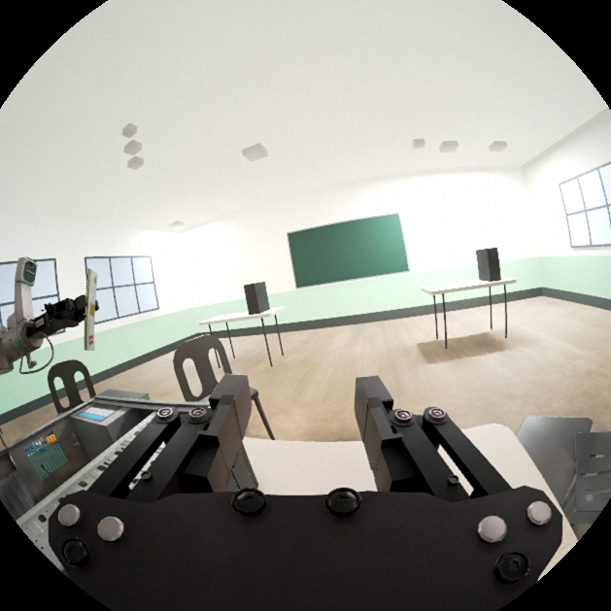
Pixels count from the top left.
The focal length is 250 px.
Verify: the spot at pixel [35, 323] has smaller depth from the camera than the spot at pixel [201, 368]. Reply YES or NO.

YES

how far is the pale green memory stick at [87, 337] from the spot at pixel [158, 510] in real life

Roughly 40.1 cm

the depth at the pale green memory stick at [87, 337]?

Roughly 28.0 cm

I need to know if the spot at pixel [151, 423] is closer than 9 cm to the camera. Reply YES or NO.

YES

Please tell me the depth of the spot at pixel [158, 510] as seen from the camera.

Roughly 2.7 cm

